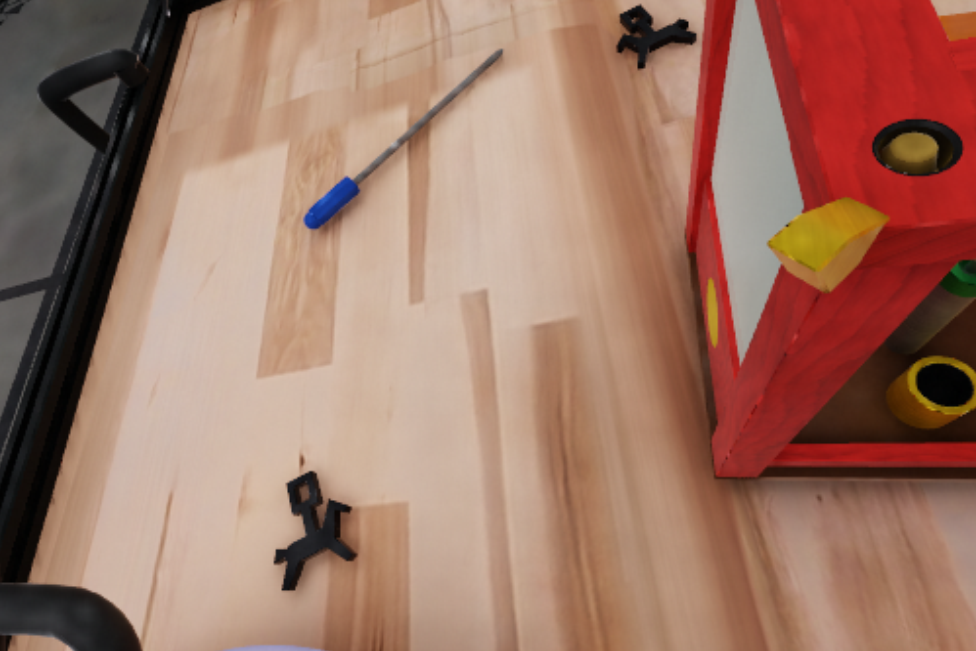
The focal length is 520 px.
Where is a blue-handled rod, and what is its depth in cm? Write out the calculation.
Position in the image: (323, 214)
Opposite edges: (306, 226), (502, 50)
Span in pixels = √((502 − 306)² + (226 − 50)²) = 263 px
Actual span ≈ 16.9 cm
Distance = focal length × actual span ÷ span in pixels = 520 × 16.9 ÷ 263 = 33.4 cm
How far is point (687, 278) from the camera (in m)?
0.238
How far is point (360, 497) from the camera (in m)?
0.239
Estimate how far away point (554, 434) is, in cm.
22.6
